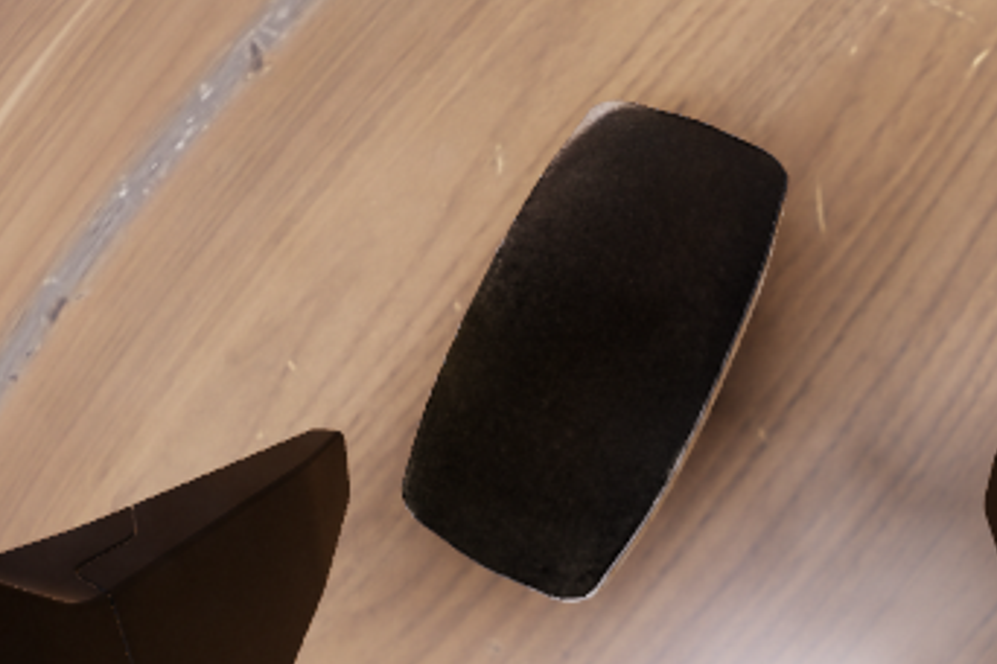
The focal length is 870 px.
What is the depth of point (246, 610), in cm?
7.9
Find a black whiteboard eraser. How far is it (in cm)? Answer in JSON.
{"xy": [508, 438], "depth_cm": 18.8}
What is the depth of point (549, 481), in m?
0.183
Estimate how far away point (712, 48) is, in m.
0.235
